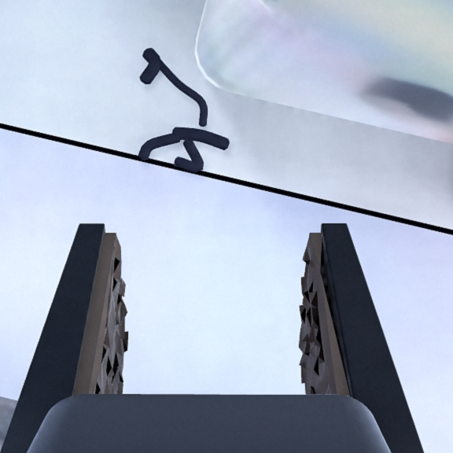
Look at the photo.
(1) Give the along-axis distance from the fingertip plane to the surface at 360,46.
Solution: Approx. 0.080 meters
(2) So is the surface at 360,46 left of the fingers, or right of them?
Solution: Right
